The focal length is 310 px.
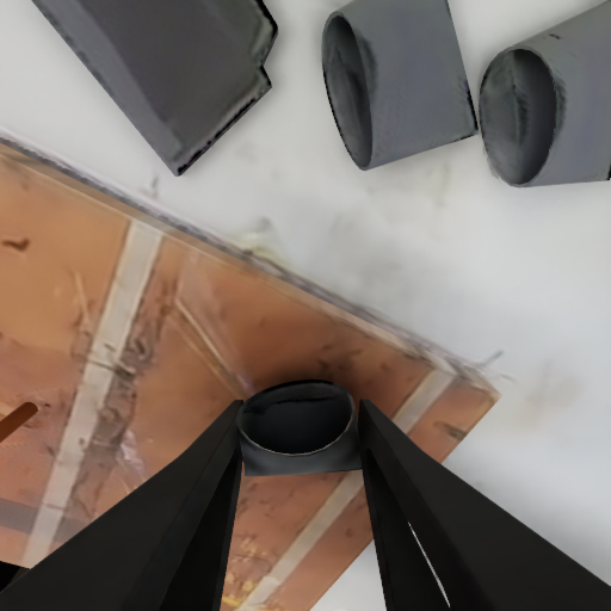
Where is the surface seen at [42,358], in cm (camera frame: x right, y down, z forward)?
(-9.1, 1.8, 10.9)

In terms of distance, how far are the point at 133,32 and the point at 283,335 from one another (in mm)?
93

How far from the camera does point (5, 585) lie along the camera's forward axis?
1.242ft

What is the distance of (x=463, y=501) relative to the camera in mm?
55

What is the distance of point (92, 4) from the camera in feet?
0.260

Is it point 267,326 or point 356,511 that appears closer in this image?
point 267,326

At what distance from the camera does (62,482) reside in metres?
0.129

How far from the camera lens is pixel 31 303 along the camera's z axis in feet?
0.333

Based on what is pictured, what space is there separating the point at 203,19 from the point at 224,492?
12.6cm

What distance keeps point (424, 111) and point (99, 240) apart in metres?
0.099

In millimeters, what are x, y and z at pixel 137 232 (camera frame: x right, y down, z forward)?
(-50, -22, 94)

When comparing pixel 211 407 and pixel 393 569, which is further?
pixel 211 407

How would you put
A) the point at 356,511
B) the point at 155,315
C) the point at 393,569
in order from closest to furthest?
the point at 393,569, the point at 155,315, the point at 356,511

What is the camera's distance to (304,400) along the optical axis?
10.4 cm

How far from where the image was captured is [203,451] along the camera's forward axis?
0.233ft

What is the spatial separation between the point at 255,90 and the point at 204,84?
0.046ft

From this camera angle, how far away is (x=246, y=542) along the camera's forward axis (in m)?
0.145
